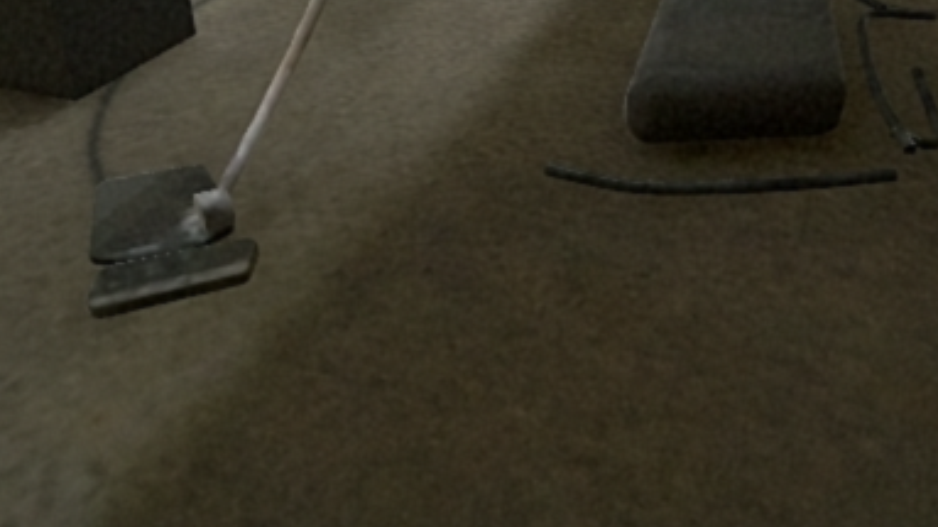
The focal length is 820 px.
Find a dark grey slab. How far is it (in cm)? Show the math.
Pixel: (713, 23)
Endpoints: (646, 41), (836, 41)
Apparent size = 836 - 646 = 190 px
Actual size ≈ 14.6 cm
Distance from the camera = focal length × actual size / apparent size = 820 × 14.6 / 190 = 63.0 cm
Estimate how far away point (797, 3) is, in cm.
68.2
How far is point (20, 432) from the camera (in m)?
0.334
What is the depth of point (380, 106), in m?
0.604
